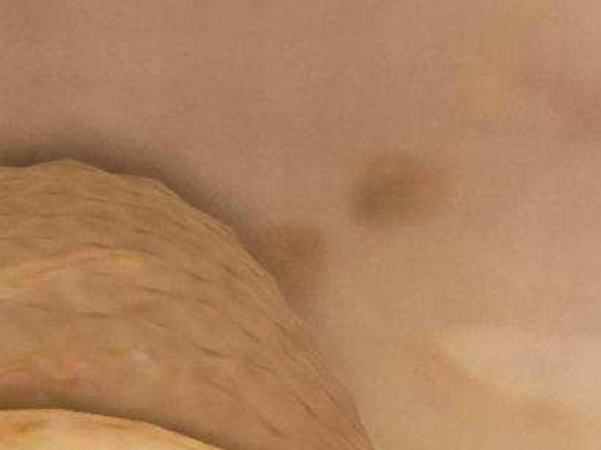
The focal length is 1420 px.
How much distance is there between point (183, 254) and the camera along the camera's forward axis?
15.5cm

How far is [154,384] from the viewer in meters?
0.119

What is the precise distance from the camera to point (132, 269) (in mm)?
144

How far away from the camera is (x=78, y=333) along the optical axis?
0.124 metres

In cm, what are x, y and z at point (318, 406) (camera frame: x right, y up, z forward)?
(0.2, -1.8, 13.8)

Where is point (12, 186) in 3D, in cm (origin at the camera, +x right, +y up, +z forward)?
(-3.6, 0.5, 17.4)

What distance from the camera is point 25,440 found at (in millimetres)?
97

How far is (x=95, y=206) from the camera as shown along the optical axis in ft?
0.540

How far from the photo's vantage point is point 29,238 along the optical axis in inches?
5.83

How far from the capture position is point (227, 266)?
0.163 meters

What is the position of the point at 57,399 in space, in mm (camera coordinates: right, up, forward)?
(-19, -14, 112)

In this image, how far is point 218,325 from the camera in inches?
5.47
